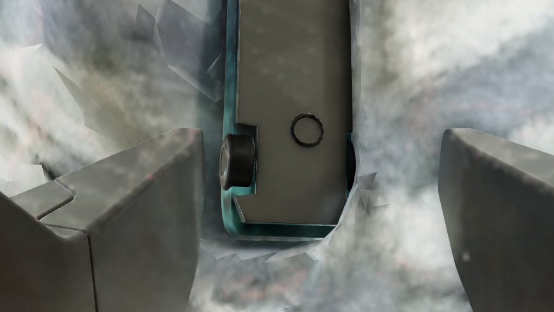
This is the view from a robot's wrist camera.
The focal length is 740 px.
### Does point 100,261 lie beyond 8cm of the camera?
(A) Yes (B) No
(B) No

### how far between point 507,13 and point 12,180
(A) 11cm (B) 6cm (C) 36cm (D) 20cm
(A) 11cm

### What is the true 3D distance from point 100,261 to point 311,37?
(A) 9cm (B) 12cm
(A) 9cm

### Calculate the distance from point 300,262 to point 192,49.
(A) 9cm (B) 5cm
(B) 5cm

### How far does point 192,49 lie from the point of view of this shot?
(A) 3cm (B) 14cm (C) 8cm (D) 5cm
(B) 14cm

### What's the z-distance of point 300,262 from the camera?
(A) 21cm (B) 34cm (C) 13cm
(C) 13cm

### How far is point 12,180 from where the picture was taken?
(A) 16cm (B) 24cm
(A) 16cm

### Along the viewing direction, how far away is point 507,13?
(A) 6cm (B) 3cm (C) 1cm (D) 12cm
(D) 12cm

